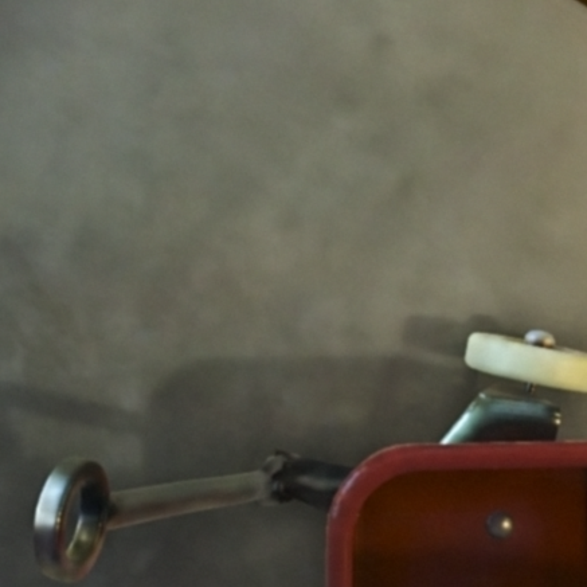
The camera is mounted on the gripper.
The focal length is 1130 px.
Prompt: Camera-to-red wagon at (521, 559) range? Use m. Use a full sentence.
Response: Measured from the camera, the red wagon at (521, 559) is 0.156 meters away.

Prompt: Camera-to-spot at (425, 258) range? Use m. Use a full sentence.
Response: Measured from the camera, the spot at (425, 258) is 0.179 meters away.

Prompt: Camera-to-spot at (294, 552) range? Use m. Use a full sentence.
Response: Measured from the camera, the spot at (294, 552) is 0.182 meters away.

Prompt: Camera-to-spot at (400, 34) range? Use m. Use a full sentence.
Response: Measured from the camera, the spot at (400, 34) is 0.176 meters away.

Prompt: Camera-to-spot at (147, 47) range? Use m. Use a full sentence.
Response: Measured from the camera, the spot at (147, 47) is 0.176 meters away.

